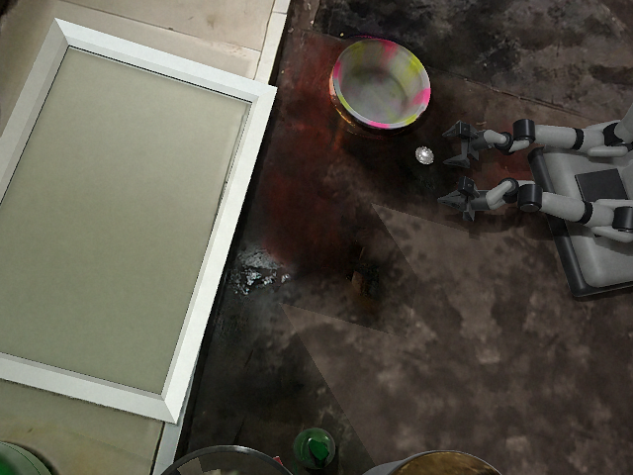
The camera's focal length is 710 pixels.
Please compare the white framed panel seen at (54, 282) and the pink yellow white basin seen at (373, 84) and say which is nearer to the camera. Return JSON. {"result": "white framed panel"}
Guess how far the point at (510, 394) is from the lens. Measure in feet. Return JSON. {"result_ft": 6.9}
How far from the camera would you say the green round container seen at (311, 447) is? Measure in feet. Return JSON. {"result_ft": 5.5}
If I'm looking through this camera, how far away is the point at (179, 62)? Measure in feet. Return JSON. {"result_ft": 6.7}
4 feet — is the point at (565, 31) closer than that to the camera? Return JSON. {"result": false}
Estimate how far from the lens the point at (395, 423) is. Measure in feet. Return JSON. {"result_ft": 6.6}
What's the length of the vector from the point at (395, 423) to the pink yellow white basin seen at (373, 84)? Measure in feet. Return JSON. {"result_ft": 3.5}
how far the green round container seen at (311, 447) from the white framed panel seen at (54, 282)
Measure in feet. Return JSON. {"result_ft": 2.5}
